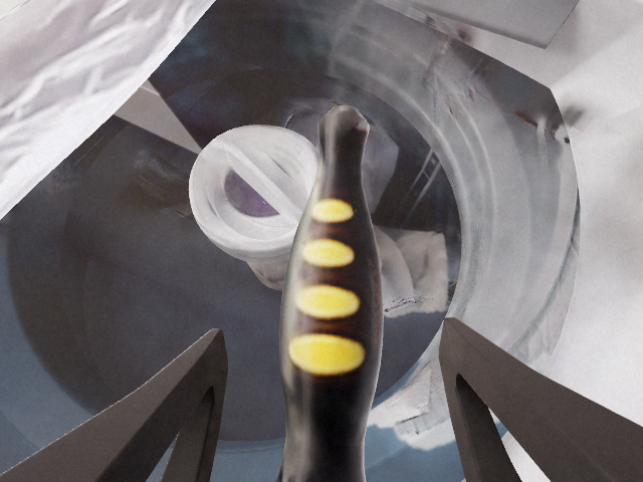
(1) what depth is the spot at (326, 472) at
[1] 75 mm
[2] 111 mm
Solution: 2
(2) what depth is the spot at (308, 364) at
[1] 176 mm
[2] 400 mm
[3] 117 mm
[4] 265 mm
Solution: 3
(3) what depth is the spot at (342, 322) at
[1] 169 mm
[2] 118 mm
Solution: 2
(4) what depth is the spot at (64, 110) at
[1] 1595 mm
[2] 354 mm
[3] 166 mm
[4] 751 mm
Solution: 3
